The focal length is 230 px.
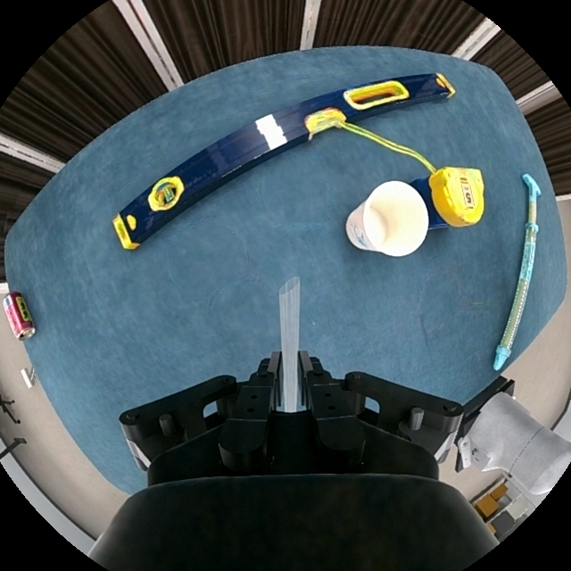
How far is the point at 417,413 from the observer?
0.06m

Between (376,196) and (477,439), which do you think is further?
(477,439)

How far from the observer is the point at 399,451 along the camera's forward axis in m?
0.05

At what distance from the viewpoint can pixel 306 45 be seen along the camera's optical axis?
52.8 centimetres

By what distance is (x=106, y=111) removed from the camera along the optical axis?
0.39 meters

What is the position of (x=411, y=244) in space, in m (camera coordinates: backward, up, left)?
(-0.198, 0.039, -0.122)

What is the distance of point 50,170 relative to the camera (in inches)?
15.67

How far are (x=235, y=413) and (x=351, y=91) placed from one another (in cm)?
35.5

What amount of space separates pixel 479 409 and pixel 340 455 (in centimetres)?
51.2

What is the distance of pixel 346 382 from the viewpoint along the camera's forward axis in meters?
0.10

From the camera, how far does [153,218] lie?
0.764 feet

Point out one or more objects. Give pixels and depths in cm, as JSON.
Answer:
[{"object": "clear tube", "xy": [292, 328], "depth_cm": 12.8}, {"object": "yellow tape measure", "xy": [462, 209], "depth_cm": 18.2}, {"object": "white paper cup", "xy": [401, 233], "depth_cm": 22.9}, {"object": "red drink can", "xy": [28, 326], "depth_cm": 23.5}]

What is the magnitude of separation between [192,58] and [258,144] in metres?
0.55

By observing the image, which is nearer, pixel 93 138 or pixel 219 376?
pixel 219 376

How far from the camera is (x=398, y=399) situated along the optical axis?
2.96 inches

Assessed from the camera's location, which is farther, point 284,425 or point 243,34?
point 243,34

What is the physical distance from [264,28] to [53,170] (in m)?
0.80

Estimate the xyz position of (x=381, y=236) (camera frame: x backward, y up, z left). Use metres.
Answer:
(-0.264, 0.060, -0.118)
